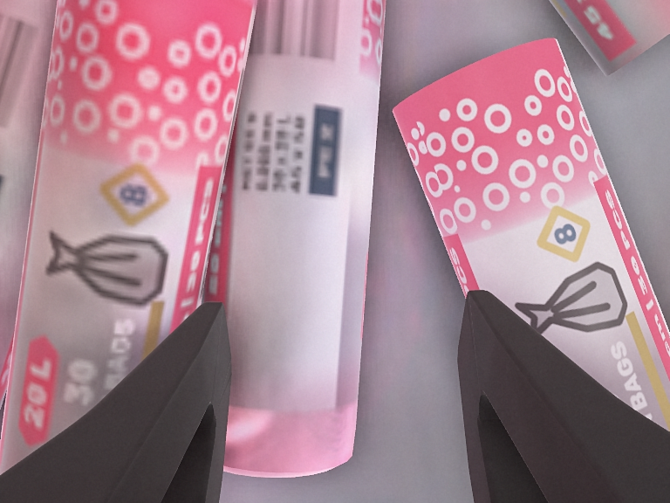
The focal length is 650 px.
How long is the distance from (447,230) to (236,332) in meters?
0.04

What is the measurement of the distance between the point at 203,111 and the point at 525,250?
0.175ft

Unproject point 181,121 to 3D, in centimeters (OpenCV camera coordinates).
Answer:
(-2.2, -1.9, 9.3)

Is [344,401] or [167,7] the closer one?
[167,7]

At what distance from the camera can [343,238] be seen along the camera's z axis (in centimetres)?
10.6

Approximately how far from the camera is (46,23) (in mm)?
100

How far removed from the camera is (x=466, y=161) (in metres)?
0.10

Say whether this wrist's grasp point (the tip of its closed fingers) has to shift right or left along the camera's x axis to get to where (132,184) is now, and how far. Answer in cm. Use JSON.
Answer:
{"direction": "left", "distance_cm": 3.0}

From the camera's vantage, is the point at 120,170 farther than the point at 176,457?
Yes

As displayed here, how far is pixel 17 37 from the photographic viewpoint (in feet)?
0.32

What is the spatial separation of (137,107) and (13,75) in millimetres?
24

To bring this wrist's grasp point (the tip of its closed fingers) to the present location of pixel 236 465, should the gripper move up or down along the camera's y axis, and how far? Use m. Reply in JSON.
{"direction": "down", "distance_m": 0.023}

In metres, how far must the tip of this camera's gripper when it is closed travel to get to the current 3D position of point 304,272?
0.01

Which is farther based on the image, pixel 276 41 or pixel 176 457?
pixel 276 41

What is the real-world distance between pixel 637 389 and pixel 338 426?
0.156 feet

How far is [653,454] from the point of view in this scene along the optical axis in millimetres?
52

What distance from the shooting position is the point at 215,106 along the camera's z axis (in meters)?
0.10

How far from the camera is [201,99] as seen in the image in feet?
0.31

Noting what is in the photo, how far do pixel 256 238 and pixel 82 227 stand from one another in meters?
0.03

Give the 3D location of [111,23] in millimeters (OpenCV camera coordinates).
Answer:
(-30, -31, 88)

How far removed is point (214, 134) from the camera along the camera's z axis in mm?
98

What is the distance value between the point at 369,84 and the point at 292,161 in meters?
0.02

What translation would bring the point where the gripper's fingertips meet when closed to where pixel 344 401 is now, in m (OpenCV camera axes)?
(0.000, 0.013, 0.011)

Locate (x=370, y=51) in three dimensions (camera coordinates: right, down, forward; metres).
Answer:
(0.006, -0.033, 0.108)

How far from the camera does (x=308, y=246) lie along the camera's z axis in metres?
0.10
